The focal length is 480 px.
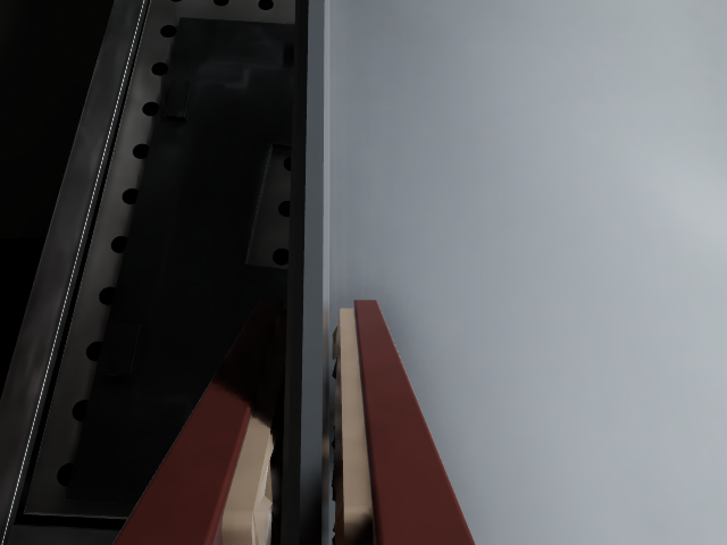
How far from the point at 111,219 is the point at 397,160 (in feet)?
0.946

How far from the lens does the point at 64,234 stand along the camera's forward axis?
0.315 m

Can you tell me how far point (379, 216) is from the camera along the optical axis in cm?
8.9

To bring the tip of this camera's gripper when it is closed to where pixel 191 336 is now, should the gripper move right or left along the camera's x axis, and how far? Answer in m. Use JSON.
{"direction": "left", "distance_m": 0.098}

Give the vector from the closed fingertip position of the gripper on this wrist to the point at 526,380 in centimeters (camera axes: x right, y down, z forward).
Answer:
(3.4, 0.3, 0.9)

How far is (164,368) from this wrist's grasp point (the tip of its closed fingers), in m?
0.244

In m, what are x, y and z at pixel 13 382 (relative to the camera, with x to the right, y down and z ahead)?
(-0.207, 0.065, 0.285)

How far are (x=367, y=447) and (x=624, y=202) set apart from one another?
78 mm

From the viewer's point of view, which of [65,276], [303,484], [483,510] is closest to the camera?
[303,484]

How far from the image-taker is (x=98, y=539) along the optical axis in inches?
10.34

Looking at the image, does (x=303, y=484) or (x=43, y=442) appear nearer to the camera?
(x=303, y=484)

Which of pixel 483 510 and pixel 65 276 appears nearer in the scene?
pixel 483 510

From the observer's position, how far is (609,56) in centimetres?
10.2

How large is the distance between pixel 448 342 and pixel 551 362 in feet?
0.059

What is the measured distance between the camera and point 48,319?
29.7 cm

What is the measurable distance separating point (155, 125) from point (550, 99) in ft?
1.008

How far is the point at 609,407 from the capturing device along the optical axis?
0.081m

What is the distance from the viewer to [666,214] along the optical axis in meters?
0.092

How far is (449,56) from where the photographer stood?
0.100m

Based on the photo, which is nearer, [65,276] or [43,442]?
[43,442]

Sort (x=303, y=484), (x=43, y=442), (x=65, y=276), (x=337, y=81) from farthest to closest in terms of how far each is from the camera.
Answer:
(x=65, y=276)
(x=43, y=442)
(x=337, y=81)
(x=303, y=484)

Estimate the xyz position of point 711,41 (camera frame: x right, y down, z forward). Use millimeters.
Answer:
(76, -50, 105)

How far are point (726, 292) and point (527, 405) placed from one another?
1.72 inches

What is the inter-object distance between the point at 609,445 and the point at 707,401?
0.019 metres

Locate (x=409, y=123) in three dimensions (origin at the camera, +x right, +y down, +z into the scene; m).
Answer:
(0.009, -0.029, 0.095)

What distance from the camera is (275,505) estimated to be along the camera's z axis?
0.041 meters

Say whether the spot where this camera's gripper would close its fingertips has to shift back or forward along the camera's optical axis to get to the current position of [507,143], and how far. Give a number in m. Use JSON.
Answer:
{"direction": "forward", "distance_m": 0.022}
